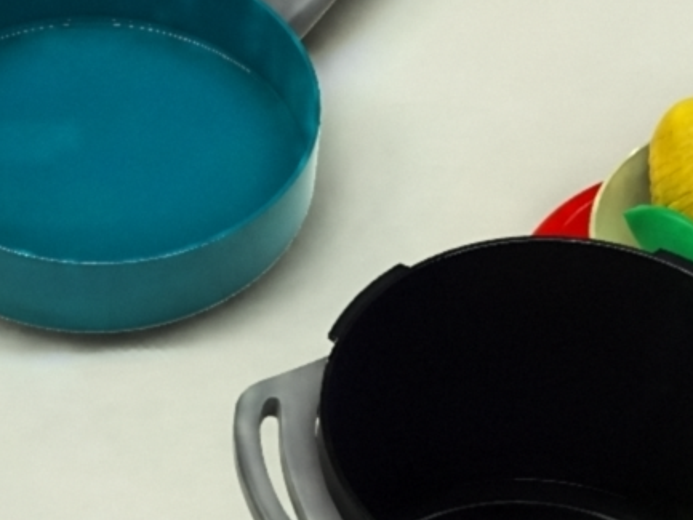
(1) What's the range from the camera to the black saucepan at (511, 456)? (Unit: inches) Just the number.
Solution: 45.7
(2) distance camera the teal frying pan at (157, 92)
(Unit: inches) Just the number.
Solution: 49.3
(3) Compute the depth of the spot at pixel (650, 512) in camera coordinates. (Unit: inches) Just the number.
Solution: 45.6
